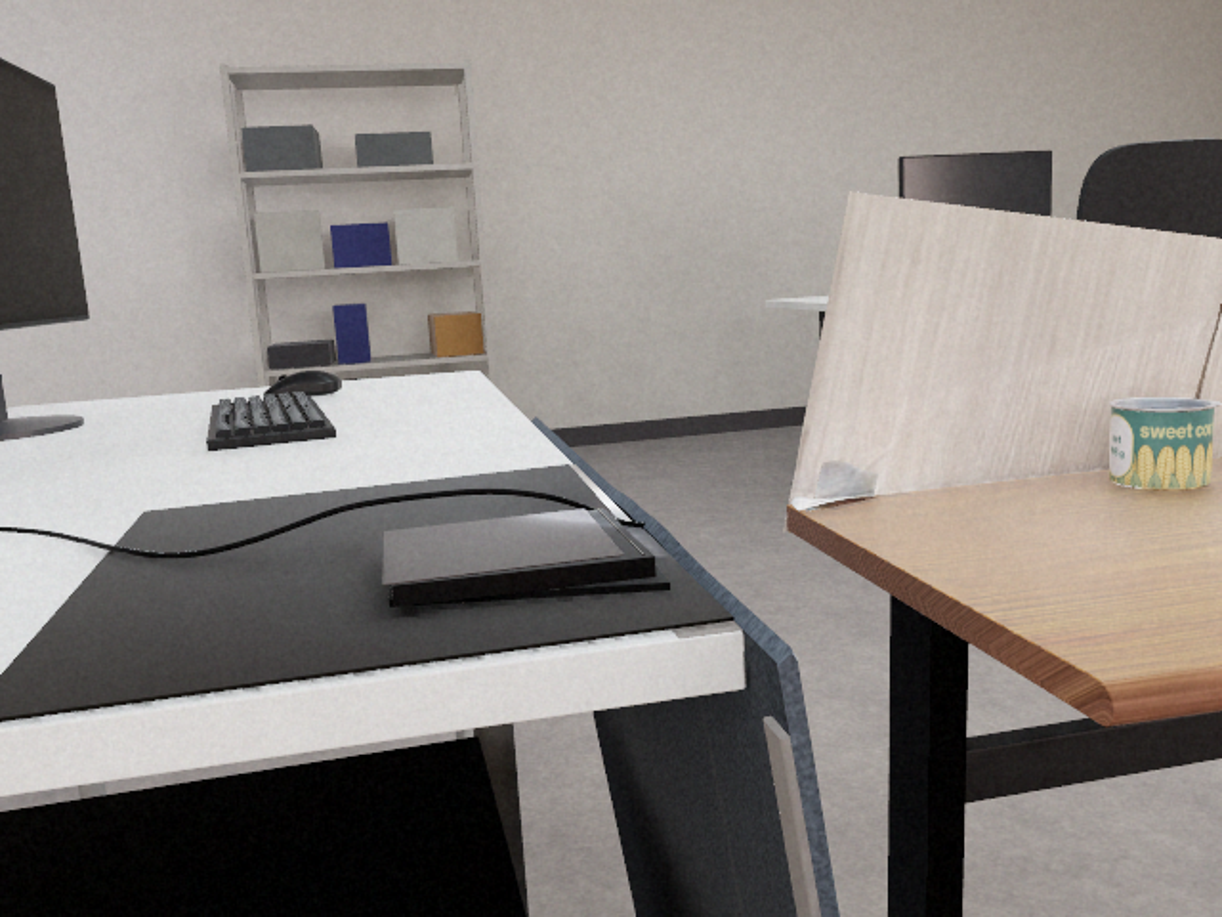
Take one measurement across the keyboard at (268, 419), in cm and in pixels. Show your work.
Physical size ~ 13.0 cm
Edges: (208, 426), (324, 413)
Size in pixels = sqrt((324 - 208)**2 + (426 - 413)**2) = 117 px
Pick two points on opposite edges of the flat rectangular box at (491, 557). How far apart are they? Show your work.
Physical size ~ 13.5 cm
Edges: (384, 564), (647, 548)
Size in pixels = sqrt((647 - 384)**2 + (564 - 548)**2) = 263 px
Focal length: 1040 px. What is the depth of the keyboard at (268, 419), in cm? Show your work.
Distance from the camera = focal length * physical size / size in pixels = 1040 * 13.0 / 117 = 115.6 cm
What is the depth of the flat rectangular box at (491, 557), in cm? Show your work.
Distance from the camera = focal length * physical size / size in pixels = 1040 * 13.5 / 263 = 53.4 cm
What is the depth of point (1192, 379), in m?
0.797
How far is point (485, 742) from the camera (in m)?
1.015
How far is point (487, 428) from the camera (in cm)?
111.7
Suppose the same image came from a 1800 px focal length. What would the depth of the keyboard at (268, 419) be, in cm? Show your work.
Distance from the camera = focal length * physical size / size in pixels = 1800 * 13.0 / 117 = 200.0 cm
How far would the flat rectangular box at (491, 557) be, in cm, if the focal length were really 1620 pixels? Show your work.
Distance from the camera = focal length * physical size / size in pixels = 1620 * 13.5 / 263 = 83.2 cm
